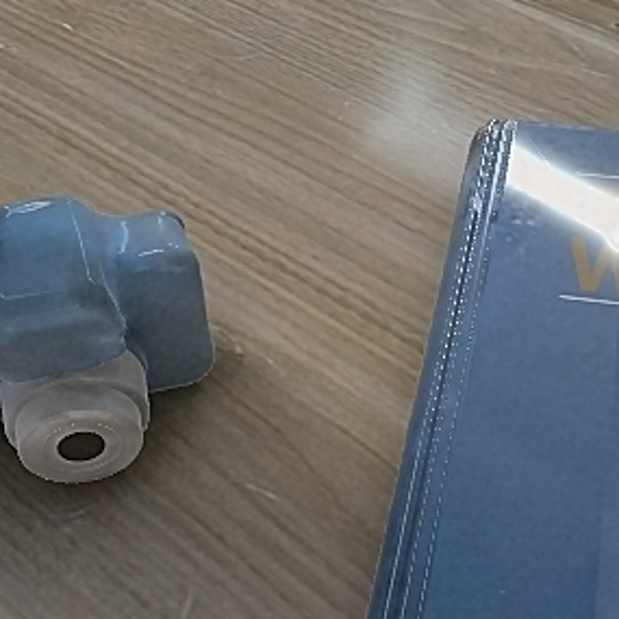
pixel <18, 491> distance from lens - 295 millimetres
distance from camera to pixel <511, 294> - 303 millimetres
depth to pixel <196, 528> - 284 millimetres
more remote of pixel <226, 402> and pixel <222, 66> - pixel <222, 66>
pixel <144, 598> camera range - 271 millimetres
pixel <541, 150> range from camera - 344 millimetres
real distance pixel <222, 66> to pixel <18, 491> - 190 millimetres
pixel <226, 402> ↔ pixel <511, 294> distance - 81 millimetres
